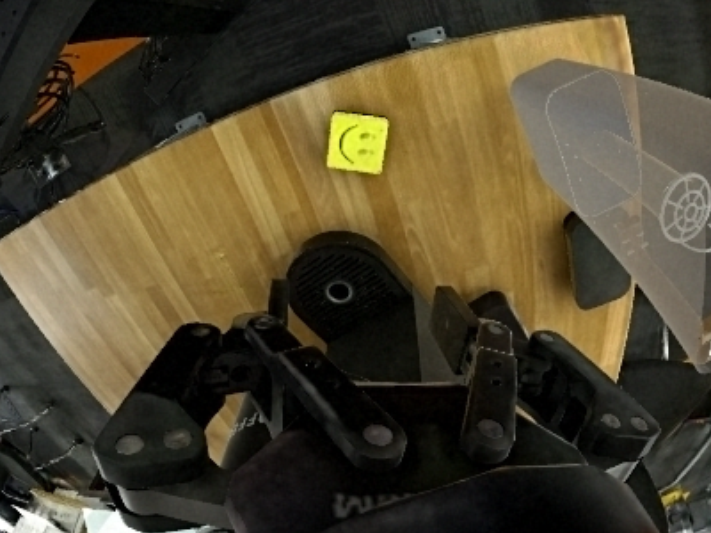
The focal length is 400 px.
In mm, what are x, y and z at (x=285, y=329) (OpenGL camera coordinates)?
(-21, -19, -116)

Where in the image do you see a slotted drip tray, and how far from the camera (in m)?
[399, 292], 0.420 m

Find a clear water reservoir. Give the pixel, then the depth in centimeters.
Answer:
[642,160], 15.5 centimeters

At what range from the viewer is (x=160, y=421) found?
0.239ft

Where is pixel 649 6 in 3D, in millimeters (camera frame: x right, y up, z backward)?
(908, 754, -797)

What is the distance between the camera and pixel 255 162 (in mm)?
381

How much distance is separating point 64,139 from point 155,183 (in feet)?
0.55

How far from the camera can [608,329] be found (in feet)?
1.55

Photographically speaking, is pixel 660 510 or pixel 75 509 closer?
pixel 660 510

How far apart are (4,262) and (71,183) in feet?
2.92

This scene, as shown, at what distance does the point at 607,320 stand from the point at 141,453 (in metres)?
0.56

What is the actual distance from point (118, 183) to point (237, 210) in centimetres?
14.8

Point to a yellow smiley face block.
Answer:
(354, 137)

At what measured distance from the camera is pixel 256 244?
0.43 m

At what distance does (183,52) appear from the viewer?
889 millimetres

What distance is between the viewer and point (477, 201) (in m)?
0.39

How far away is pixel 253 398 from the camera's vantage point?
119 millimetres

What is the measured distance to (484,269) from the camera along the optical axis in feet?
1.43

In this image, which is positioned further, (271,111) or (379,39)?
(379,39)
